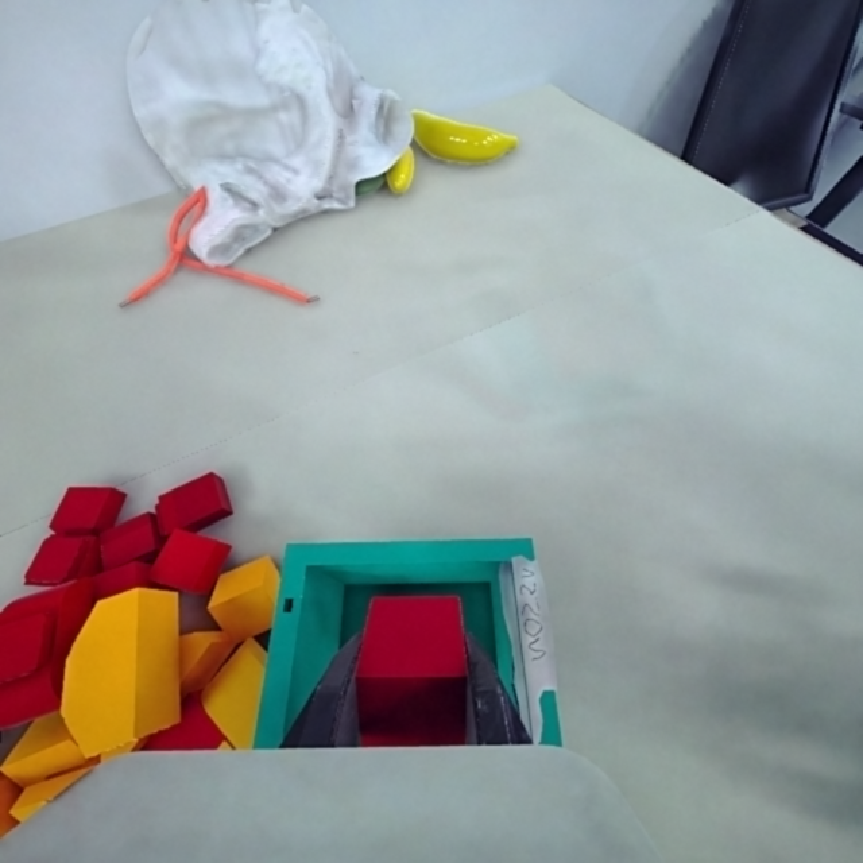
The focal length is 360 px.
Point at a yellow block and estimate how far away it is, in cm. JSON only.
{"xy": [259, 581], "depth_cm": 21.4}
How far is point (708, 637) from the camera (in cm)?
22.2
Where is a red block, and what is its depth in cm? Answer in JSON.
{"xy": [201, 503], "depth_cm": 25.1}
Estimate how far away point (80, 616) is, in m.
0.20
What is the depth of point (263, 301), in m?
0.37
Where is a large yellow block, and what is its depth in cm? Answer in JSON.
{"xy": [112, 707], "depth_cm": 15.9}
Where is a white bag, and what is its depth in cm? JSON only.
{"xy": [305, 107], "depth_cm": 35.5}
